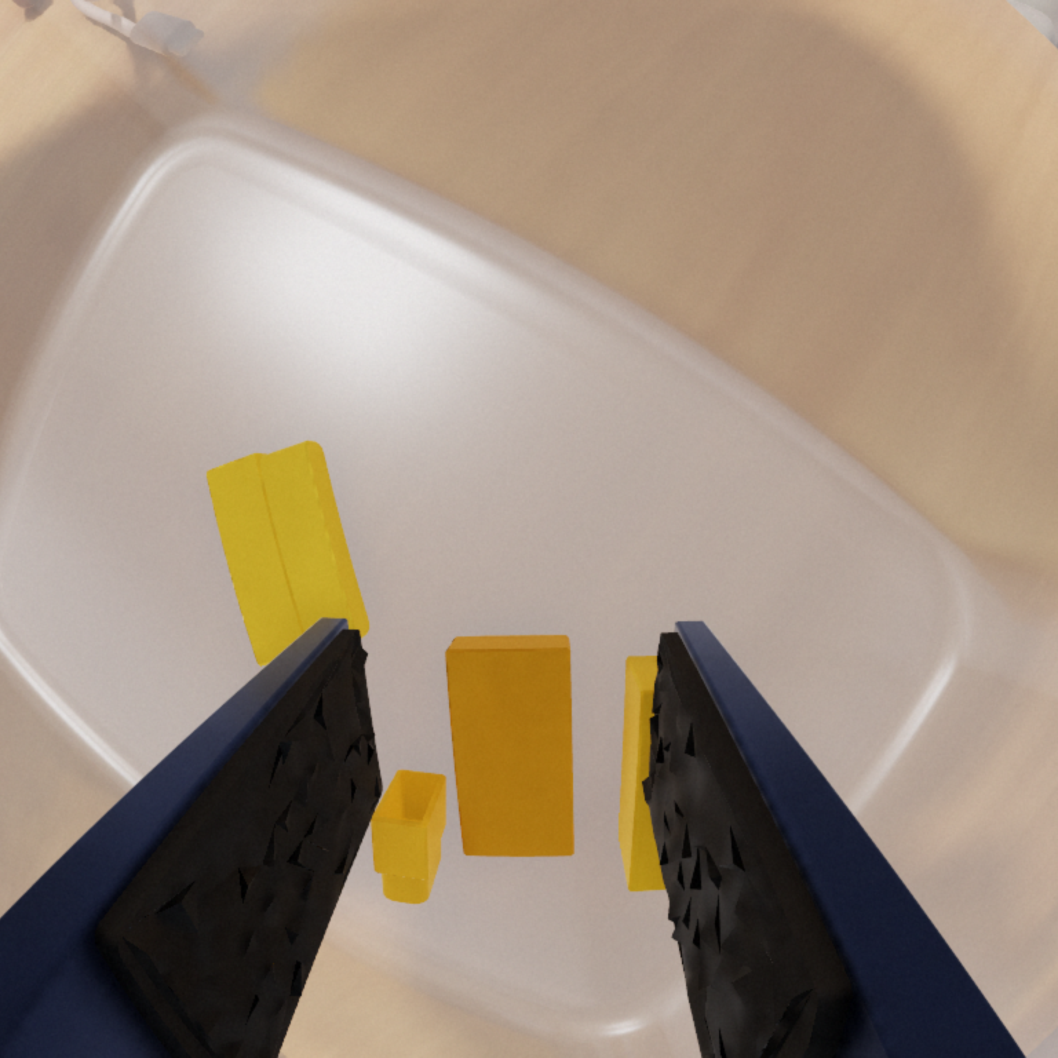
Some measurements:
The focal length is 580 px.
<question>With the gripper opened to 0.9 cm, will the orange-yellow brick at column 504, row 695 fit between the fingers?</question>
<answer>Nope.</answer>
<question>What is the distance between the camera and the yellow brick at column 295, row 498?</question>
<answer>9.3 cm from the camera.</answer>
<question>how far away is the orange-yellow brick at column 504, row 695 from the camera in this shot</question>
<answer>Approximately 9.1 cm.</answer>
